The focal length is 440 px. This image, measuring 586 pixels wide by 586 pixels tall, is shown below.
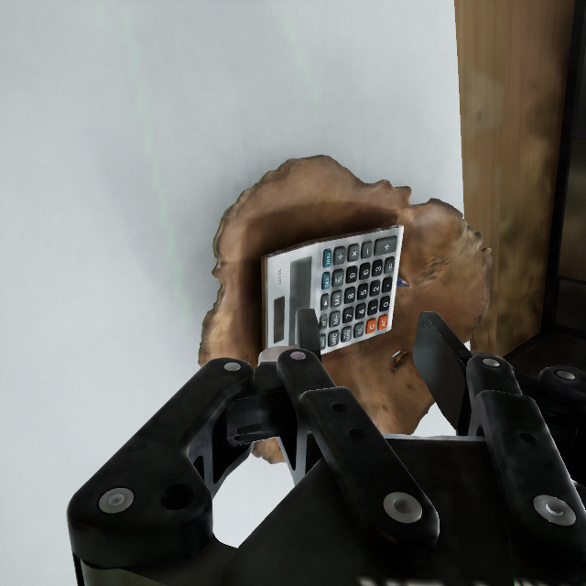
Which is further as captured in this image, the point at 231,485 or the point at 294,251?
the point at 231,485

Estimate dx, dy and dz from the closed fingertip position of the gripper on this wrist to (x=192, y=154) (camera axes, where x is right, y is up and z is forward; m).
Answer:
(-0.095, 0.108, 0.123)

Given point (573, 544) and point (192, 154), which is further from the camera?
point (192, 154)

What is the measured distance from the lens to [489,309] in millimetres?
1967

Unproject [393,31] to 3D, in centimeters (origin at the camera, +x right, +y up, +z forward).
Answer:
(8.3, 21.6, 36.3)

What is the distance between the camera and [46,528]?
304mm

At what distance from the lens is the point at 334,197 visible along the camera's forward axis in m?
0.329

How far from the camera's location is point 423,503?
0.071 metres

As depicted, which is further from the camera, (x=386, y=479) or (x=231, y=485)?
(x=231, y=485)

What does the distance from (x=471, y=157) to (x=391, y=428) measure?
146.6 cm

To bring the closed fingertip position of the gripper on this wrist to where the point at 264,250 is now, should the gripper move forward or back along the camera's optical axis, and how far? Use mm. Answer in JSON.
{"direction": "forward", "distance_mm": 142}

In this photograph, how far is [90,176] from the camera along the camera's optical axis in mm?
263

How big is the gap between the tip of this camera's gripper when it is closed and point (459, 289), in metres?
0.294

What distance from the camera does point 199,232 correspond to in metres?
0.312

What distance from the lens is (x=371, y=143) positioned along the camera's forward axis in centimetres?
38.0

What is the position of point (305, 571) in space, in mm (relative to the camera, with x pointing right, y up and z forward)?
(2, -42, 66)

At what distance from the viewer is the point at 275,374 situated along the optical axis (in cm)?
12.5

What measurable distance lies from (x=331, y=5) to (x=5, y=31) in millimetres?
217

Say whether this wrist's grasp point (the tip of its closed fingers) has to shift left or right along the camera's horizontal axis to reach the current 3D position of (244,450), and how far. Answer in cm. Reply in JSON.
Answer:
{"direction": "left", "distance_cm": 4.1}

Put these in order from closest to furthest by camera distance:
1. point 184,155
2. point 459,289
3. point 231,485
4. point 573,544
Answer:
1. point 573,544
2. point 184,155
3. point 231,485
4. point 459,289

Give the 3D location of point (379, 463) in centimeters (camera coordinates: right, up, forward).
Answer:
(1.6, -3.1, 7.9)

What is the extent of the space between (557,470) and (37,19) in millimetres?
294

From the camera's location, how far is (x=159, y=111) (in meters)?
0.276

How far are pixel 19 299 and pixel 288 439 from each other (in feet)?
0.696

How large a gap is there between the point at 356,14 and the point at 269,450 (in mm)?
341

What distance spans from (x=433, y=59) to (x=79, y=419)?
1.356ft

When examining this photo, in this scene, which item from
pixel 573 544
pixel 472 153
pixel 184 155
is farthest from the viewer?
pixel 472 153
